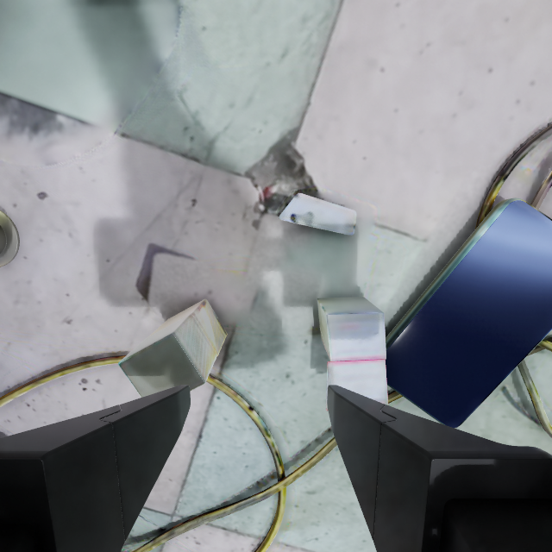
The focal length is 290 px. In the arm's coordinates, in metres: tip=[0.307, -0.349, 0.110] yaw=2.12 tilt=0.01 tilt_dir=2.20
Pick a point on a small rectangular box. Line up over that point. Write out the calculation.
Small rectangular box: at (179, 358)
Spot straight below the gripper: (265, 318)
Offset right in the image ~ -0.044 m
Offset up in the image ~ 0.002 m
Image right, in the arm's axes = (cos(yaw), sin(yaw)) = (cos(2.12), sin(2.12)) = (-0.522, 0.853)
Image up, in the arm's axes = (-sin(yaw), cos(yaw)) = (-0.853, -0.522)
Move = offset right * image right + offset up * image up = -0.044 * (-0.522, 0.853) + 0.002 * (-0.853, -0.522) = (0.021, -0.039) m
Target = tip + move = (0.307, -0.349) + (0.021, -0.039) = (0.328, -0.388) m
Length of the move = sqrt(0.021**2 + (-0.039)**2) = 0.044 m
Lined up already (within 0.02 m)? 0.044 >= 0.02, so no
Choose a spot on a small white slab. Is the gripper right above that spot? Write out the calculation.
Small white slab: at (336, 222)
Spot straight below the gripper: (265, 318)
Offset right in the image ~ 0.050 m
Offset up in the image ~ 0.075 m
Image right, in the arm's axes = (cos(yaw), sin(yaw)) = (cos(2.12), sin(2.12)) = (-0.522, 0.853)
Image up, in the arm's axes = (-sin(yaw), cos(yaw)) = (-0.853, -0.522)
Move = offset right * image right + offset up * image up = 0.050 * (-0.522, 0.853) + 0.075 * (-0.853, -0.522) = (-0.090, 0.004) m
Target = tip + move = (0.307, -0.349) + (-0.090, 0.004) = (0.217, -0.345) m
Length of the move = sqrt((-0.090)**2 + 0.004**2) = 0.090 m
Lined up (within 0.02 m)? 0.090 >= 0.02, so no
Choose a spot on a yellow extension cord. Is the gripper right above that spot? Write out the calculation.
Yellow extension cord: at (182, 529)
Spot straight below the gripper: (265, 318)
Offset right in the image ~ -0.074 m
Offset up in the image ~ -0.190 m
Image right, in the arm's axes = (cos(yaw), sin(yaw)) = (cos(2.12), sin(2.12)) = (-0.522, 0.853)
Image up, in the arm's axes = (-sin(yaw), cos(yaw)) = (-0.853, -0.522)
Move = offset right * image right + offset up * image up = -0.074 * (-0.522, 0.853) + (-0.190) * (-0.853, -0.522) = (0.201, 0.036) m
Target = tip + move = (0.307, -0.349) + (0.201, 0.036) = (0.508, -0.313) m
Length of the move = sqrt(0.201**2 + 0.036**2) = 0.204 m
Lined up (within 0.02 m)? 0.204 >= 0.02, so no
